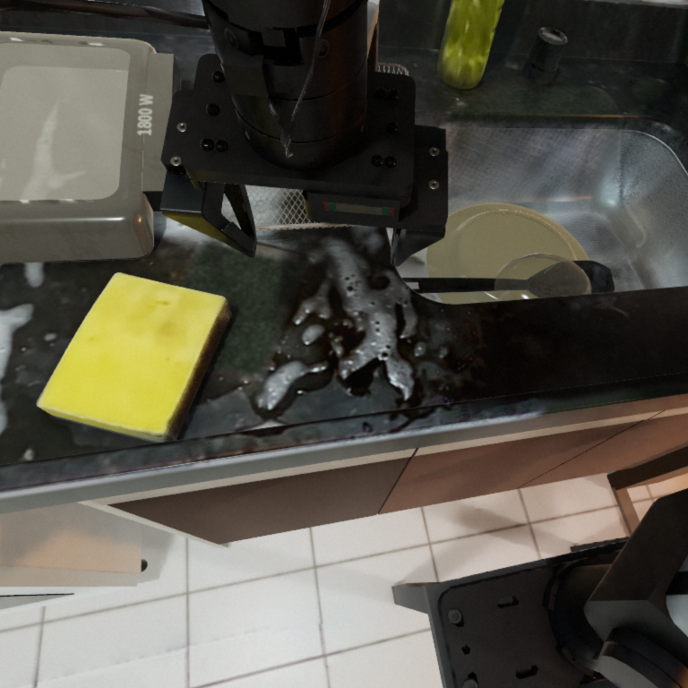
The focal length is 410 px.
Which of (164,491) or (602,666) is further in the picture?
(164,491)

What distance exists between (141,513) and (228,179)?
20.42 inches

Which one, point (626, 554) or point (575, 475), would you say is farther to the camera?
point (575, 475)

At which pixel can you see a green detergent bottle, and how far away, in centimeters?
(470, 20), 49.3 centimeters

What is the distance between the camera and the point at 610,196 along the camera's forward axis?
2.050 feet

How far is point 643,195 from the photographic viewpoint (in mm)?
586

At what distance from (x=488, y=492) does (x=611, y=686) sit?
2.682 feet

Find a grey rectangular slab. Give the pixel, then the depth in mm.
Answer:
(53, 128), 418 mm

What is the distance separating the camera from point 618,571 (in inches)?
5.88

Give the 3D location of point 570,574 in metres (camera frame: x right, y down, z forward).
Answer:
(0.149, 0.153, 0.228)

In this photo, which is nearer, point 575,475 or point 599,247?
point 599,247

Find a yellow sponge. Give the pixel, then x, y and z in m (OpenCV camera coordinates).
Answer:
(158,330), at (-0.130, -0.003, 0.323)

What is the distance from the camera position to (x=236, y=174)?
0.664 feet

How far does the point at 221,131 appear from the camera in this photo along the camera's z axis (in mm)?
211

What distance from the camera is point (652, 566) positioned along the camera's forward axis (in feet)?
0.432

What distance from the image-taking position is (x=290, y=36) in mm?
163

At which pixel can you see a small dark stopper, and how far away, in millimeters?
[547, 65], 554 millimeters

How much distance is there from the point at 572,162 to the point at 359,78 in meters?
0.545

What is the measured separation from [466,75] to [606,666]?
1.962 feet

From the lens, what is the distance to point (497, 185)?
0.607m

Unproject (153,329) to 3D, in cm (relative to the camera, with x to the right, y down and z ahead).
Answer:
(-13.3, -0.4, 32.3)
